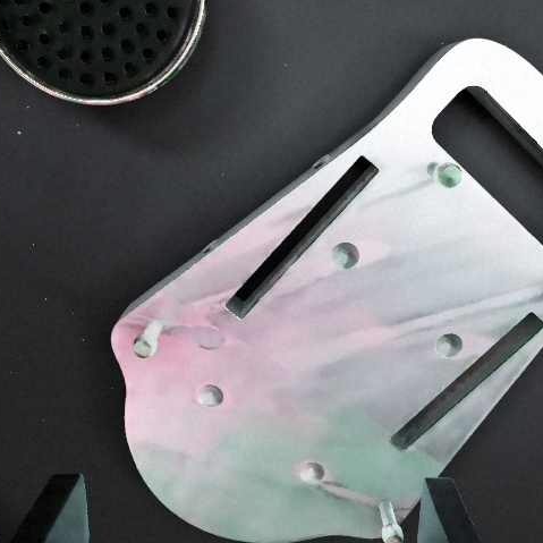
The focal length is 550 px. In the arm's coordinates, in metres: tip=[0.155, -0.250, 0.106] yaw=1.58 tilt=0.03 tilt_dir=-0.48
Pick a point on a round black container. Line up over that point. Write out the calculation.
Round black container: at (77, 99)
Going straight down, the gripper lands at: (265, 311)
Gap right in the picture ~ -0.075 m
Gap up in the picture ~ 0.097 m
Picture right, in the arm's axes = (cos(yaw), sin(yaw)) = (cos(1.58), sin(1.58)) = (-0.009, 1.000)
Picture up, in the arm's axes = (-sin(yaw), cos(yaw)) = (-1.000, -0.009)
Move = gap right * picture right + gap up * picture up = -0.075 * (-0.009, 1.000) + 0.097 * (-1.000, -0.009) = (-0.096, -0.076) m
Goal = tip + move = (0.155, -0.250) + (-0.096, -0.076) = (0.059, -0.326) m
Length of the move = sqrt((-0.096)**2 + (-0.076)**2) = 0.122 m
Lined up to begin with (within 0.02 m)? 0.122 >= 0.02, so no
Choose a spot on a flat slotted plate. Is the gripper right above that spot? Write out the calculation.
Flat slotted plate: at (231, 393)
Going straight down, the gripper lands at: (265, 311)
Gap right in the picture ~ -0.017 m
Gap up in the picture ~ -0.046 m
Picture right, in the arm's axes = (cos(yaw), sin(yaw)) = (cos(1.58), sin(1.58)) = (-0.009, 1.000)
Picture up, in the arm's axes = (-sin(yaw), cos(yaw)) = (-1.000, -0.009)
Move = gap right * picture right + gap up * picture up = -0.017 * (-0.009, 1.000) + (-0.046) * (-1.000, -0.009) = (0.046, -0.017) m
Goal = tip + move = (0.155, -0.250) + (0.046, -0.017) = (0.201, -0.267) m
Length of the move = sqrt(0.046**2 + (-0.017)**2) = 0.049 m
Lined up (within 0.02 m)? 0.049 >= 0.02, so no
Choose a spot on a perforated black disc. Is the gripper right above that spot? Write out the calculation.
Perforated black disc: at (61, 9)
Going straight down, the gripper lands at: (265, 311)
Gap right in the picture ~ -0.079 m
Gap up in the picture ~ 0.131 m
Picture right, in the arm's axes = (cos(yaw), sin(yaw)) = (cos(1.58), sin(1.58)) = (-0.009, 1.000)
Picture up, in the arm's axes = (-sin(yaw), cos(yaw)) = (-1.000, -0.009)
Move = gap right * picture right + gap up * picture up = -0.079 * (-0.009, 1.000) + 0.131 * (-1.000, -0.009) = (-0.130, -0.080) m
Goal = tip + move = (0.155, -0.250) + (-0.130, -0.080) = (0.025, -0.330) m
Length of the move = sqrt((-0.130)**2 + (-0.080)**2) = 0.153 m
Lined up (within 0.02 m)? 0.153 >= 0.02, so no
